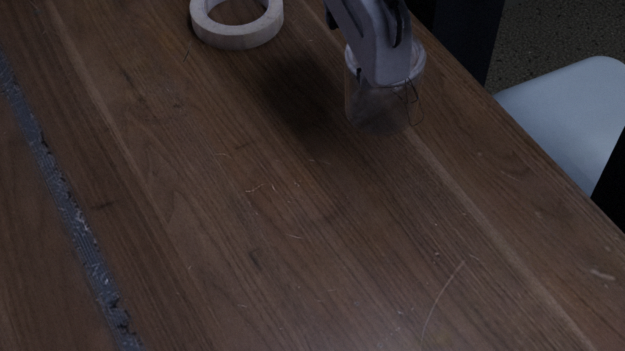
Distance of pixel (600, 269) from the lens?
Approx. 0.703 meters
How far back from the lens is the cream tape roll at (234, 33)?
Approx. 0.875 meters
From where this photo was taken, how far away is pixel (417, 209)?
Approx. 0.748 meters
